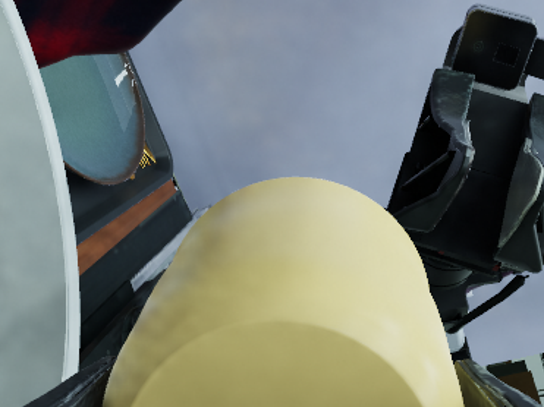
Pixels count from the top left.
What's the range from the camera to pixel [497, 138]?
[A] 0.209m [B] 0.365m
[B] 0.365m
Estimate the camera's range to pixel [471, 278].
[A] 0.476m [B] 0.270m [C] 0.087m [D] 0.153m
[A] 0.476m
Is it the case that pixel [293, 374] is closer to the camera than pixel [512, 245]?
[A] Yes [B] No
[A] Yes
How far off is pixel [461, 81] from whoever took this picture?
[A] 0.367m [B] 1.359m [C] 2.615m [D] 0.706m
[A] 0.367m
